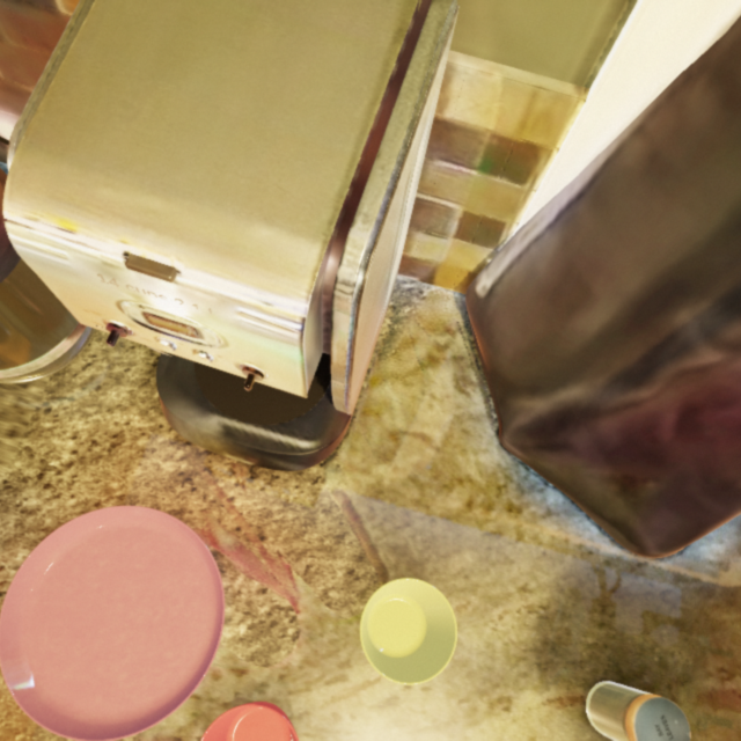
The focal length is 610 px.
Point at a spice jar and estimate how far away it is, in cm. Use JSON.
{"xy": [611, 718], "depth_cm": 49.2}
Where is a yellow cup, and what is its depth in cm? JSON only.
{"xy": [412, 648], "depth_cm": 54.5}
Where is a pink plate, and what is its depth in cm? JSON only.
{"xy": [159, 594], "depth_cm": 54.6}
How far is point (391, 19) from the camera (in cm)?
31.6
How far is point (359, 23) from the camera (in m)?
0.314
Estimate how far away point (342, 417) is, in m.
0.589
